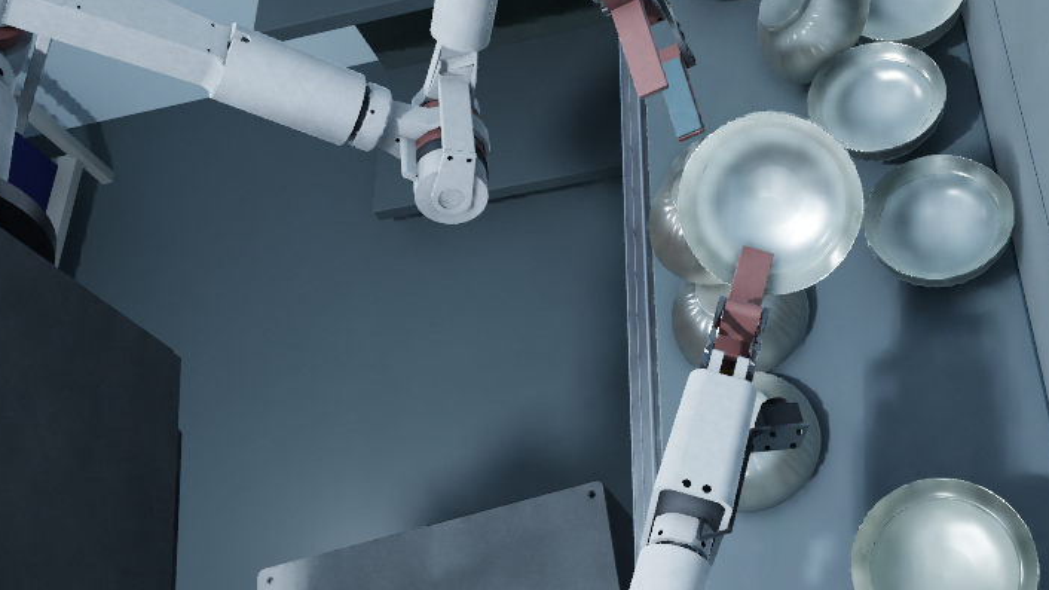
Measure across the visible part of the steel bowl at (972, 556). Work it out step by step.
Real size ~ 11.6 cm
Edges: (851, 568), (1038, 568)
Size in pixels = 1038 - 851 = 187 px
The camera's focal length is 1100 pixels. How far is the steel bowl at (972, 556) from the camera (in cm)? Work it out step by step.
Depth = focal length * real size / size in pixels = 1100 * 11.6 / 187 = 68.2 cm
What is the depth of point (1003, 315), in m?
0.874
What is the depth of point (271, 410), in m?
2.323
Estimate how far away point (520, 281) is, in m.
2.313
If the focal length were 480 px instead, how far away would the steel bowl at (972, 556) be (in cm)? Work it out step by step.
Depth = focal length * real size / size in pixels = 480 * 11.6 / 187 = 29.8 cm
